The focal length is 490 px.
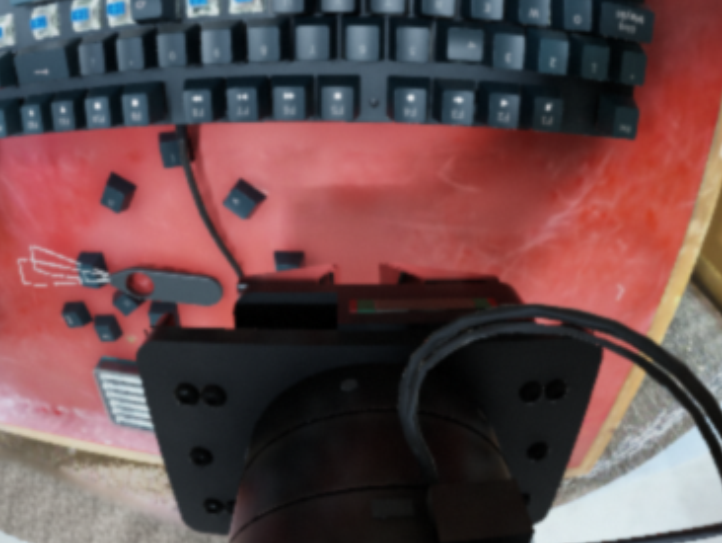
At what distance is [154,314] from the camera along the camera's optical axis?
0.947ft

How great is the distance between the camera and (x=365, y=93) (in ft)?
0.656

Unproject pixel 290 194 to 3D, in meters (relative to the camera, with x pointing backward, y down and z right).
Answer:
(-0.254, -0.041, -0.037)

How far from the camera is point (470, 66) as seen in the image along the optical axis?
0.632 feet

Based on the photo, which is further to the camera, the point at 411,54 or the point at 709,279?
the point at 709,279

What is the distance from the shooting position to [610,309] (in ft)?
0.970

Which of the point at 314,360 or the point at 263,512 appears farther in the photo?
the point at 314,360

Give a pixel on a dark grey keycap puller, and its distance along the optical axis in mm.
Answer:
(176, 287), 279 mm

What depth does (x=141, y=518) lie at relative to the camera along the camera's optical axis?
14.96 inches

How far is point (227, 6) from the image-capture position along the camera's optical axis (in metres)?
0.179

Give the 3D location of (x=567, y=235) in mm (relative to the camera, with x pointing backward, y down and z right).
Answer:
(-266, -20, 120)

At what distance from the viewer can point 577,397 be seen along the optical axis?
10.3 centimetres

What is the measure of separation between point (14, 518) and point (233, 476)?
0.430 m

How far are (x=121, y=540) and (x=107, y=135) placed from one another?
0.349 metres

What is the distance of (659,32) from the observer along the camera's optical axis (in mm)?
198

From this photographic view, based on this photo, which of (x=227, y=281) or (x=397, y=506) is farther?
(x=227, y=281)

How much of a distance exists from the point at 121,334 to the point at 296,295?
25.2 centimetres

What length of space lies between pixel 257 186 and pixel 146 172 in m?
0.064
